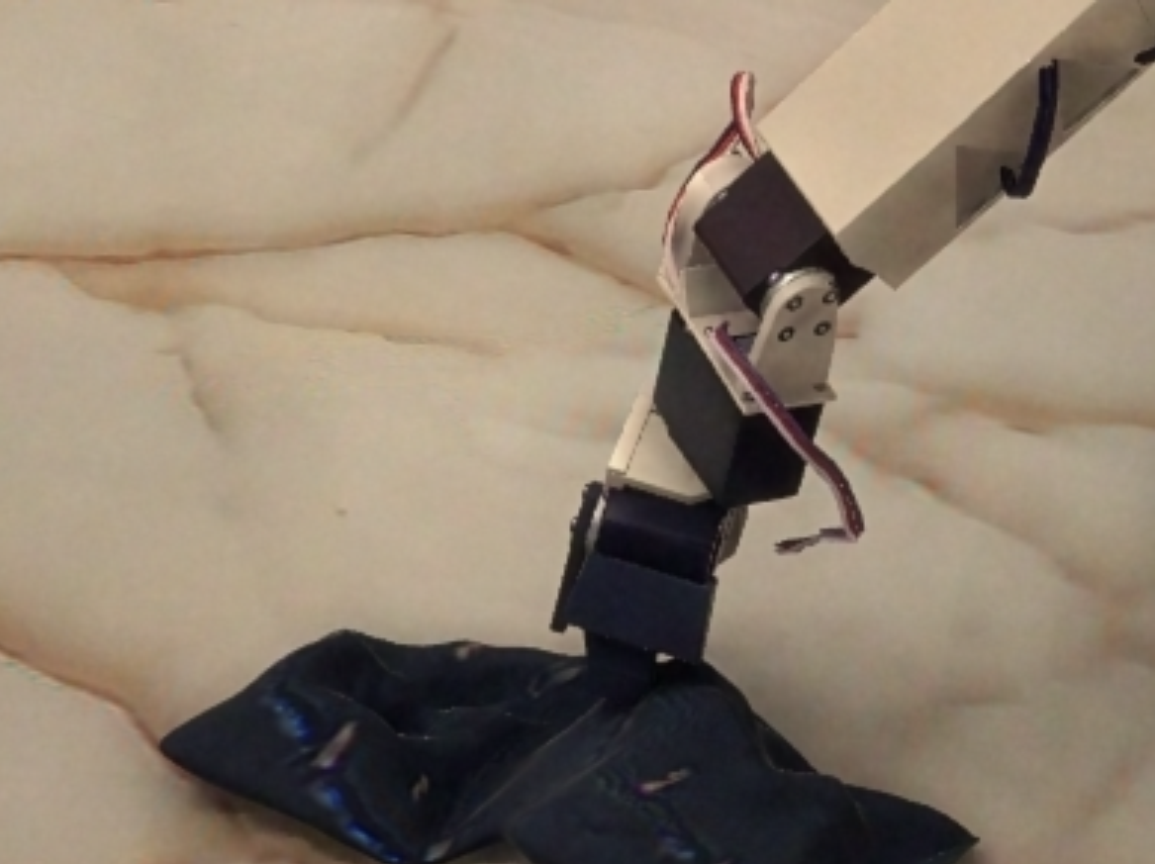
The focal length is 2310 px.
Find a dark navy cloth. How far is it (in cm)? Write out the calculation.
Location: (342, 743)
Edge pixels: (160, 744), (946, 813)
Size in the image = √((946 - 160)² + (813 - 744)²) = 789 px
Real size ≈ 22.0 cm
Depth = focal length × real size / size in the image = 2310 × 22.0 / 789 = 64.4 cm
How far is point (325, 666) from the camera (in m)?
0.64
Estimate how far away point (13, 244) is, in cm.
80.3
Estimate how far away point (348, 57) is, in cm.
89.8
